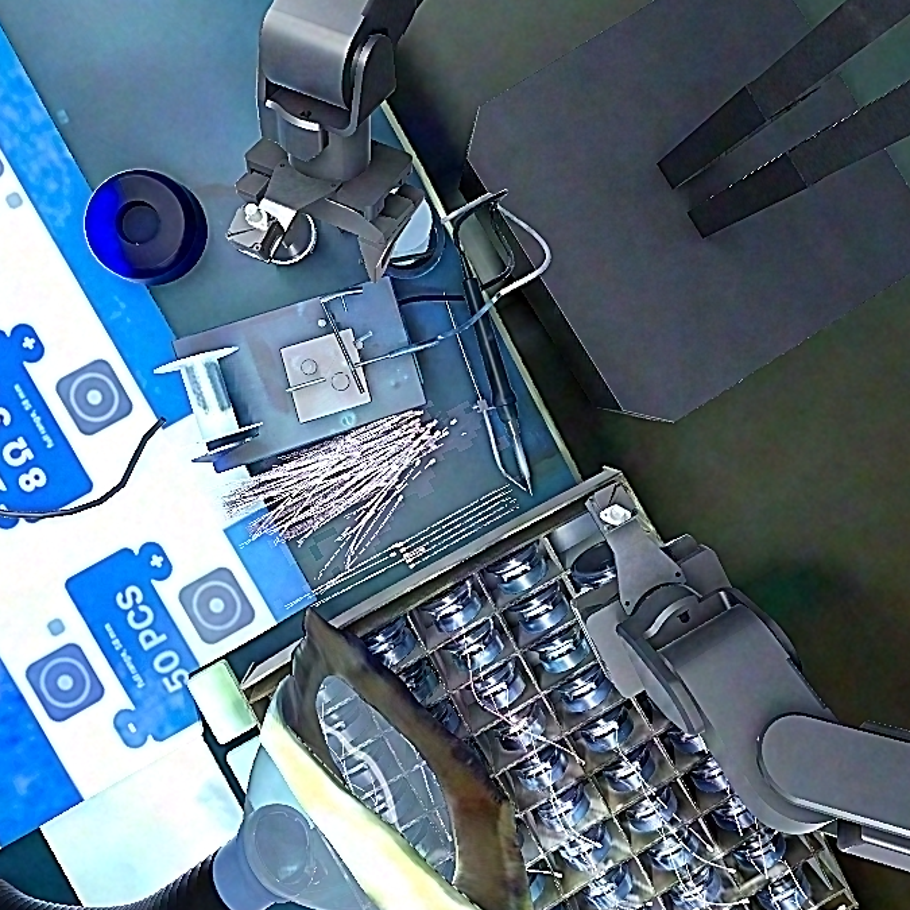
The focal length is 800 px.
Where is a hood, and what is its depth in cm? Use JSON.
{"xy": [429, 868], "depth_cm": 51.6}
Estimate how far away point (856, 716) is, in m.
1.564
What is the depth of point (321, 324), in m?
0.697
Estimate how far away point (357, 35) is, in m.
0.469
